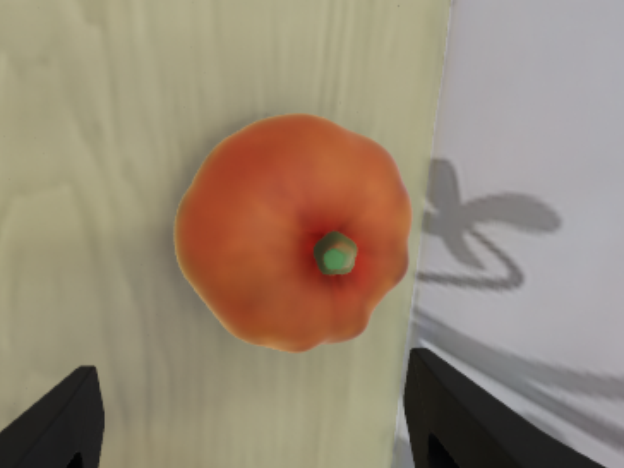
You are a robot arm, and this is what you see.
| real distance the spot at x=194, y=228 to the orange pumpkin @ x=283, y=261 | 30mm |
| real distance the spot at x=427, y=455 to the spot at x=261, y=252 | 89mm |
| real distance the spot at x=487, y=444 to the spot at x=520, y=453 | 6mm |
